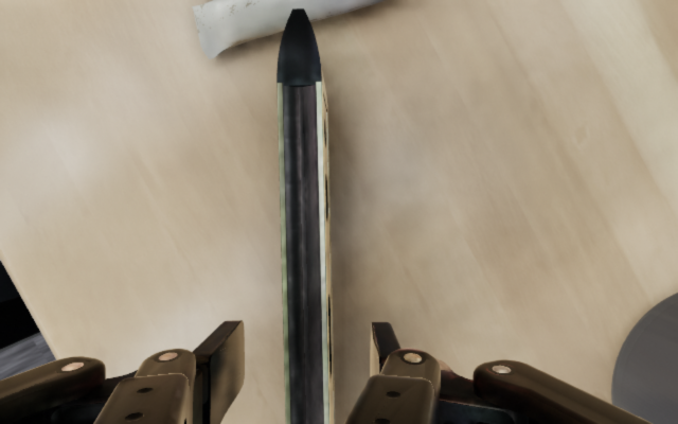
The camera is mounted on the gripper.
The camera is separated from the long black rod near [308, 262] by 13.3cm.
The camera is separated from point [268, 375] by 17.6cm.
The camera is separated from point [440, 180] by 17.3cm.
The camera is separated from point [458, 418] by 8.7cm.
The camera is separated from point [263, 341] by 17.6cm.
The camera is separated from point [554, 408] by 7.2cm.
